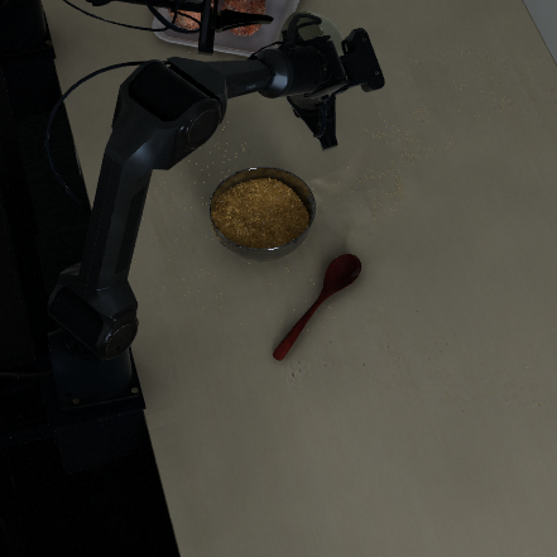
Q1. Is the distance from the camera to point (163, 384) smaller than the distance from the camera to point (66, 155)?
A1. yes

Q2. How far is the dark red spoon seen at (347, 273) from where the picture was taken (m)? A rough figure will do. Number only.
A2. 2.0

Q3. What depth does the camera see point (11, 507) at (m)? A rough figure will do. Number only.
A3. 2.4

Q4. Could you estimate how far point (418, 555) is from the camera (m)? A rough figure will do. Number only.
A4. 1.8

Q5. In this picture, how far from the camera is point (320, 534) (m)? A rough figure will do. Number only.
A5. 1.8

